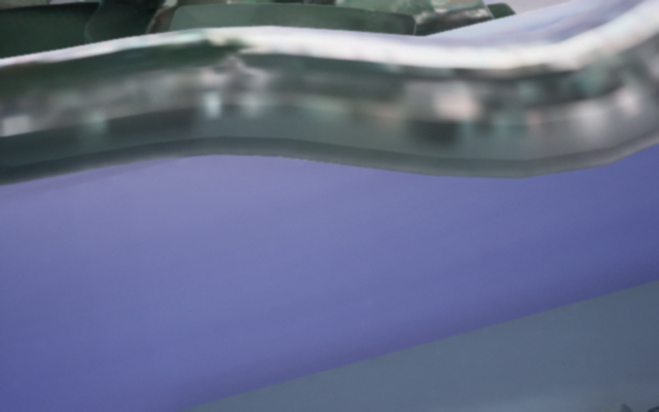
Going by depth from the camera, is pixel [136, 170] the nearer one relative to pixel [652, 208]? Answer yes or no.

yes

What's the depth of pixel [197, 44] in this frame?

0.414 metres

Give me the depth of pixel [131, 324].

0.471 metres

